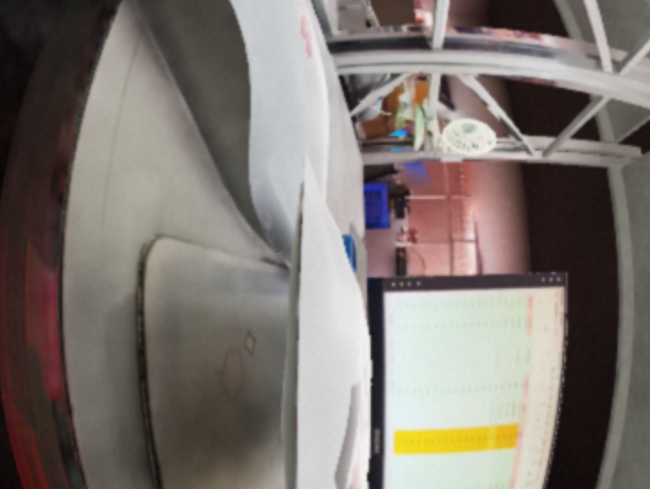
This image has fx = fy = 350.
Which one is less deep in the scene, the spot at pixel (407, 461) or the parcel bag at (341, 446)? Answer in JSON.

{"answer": "parcel bag at (341, 446)"}

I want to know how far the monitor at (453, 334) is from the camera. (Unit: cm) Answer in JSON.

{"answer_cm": 50.0}

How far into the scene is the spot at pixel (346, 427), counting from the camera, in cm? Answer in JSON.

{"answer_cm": 8.1}

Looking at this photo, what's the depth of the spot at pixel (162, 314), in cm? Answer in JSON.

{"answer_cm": 15.6}

